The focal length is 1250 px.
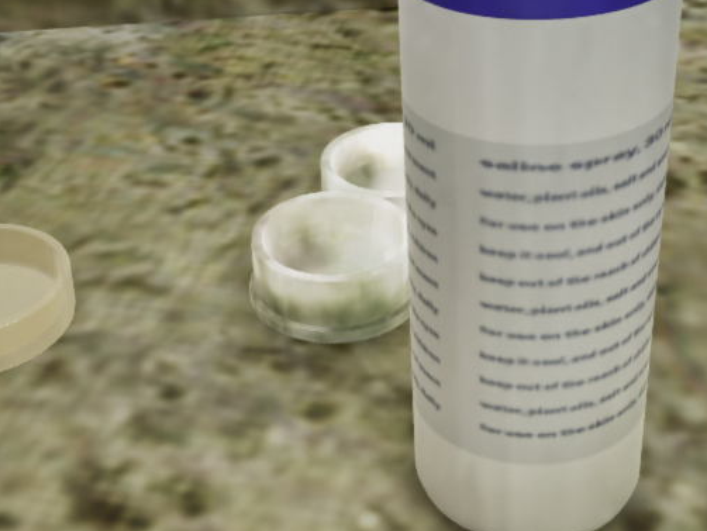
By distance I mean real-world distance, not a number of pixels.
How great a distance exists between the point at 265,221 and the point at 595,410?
86 millimetres

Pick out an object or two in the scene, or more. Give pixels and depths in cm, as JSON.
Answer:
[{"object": "white bottle", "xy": [582, 96], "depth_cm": 14.4}]

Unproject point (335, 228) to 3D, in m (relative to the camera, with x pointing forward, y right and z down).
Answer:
(0.245, -0.003, -0.007)

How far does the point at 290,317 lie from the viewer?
22.6 centimetres

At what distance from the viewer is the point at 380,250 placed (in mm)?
241

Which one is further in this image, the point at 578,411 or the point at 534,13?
the point at 578,411

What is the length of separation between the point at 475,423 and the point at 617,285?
2.9cm

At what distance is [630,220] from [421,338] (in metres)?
0.035

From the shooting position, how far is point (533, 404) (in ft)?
0.554

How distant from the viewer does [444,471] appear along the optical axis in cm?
18.4

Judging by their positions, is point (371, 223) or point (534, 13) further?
point (371, 223)

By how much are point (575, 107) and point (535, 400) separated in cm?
4.3

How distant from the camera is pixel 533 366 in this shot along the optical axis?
0.165m

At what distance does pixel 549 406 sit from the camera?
169mm

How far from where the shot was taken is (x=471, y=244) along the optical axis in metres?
0.158

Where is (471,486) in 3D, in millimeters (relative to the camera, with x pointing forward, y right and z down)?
(181, 17, 32)

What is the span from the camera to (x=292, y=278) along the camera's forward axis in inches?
8.69

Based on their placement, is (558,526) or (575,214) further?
(558,526)
